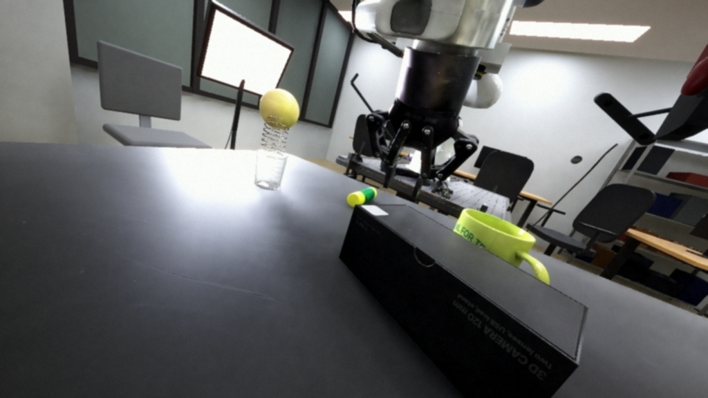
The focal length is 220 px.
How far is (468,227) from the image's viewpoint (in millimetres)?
271

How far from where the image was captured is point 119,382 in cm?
11.4

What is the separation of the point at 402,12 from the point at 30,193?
0.40m

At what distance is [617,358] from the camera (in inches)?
9.77

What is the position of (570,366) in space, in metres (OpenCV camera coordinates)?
(0.117, 0.090, 0.116)

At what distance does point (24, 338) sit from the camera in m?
0.12

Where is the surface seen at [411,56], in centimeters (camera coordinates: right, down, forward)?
(5.5, -13.6, 20.5)

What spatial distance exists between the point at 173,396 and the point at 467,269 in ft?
0.68

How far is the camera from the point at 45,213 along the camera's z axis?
0.21 metres

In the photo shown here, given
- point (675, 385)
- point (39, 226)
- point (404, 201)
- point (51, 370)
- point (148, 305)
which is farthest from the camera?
point (404, 201)

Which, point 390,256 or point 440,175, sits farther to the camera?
point 440,175

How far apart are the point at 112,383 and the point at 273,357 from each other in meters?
0.08

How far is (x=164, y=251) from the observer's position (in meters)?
0.20

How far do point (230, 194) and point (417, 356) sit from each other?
342 mm

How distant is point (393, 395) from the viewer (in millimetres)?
145

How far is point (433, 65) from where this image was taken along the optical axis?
19.5cm
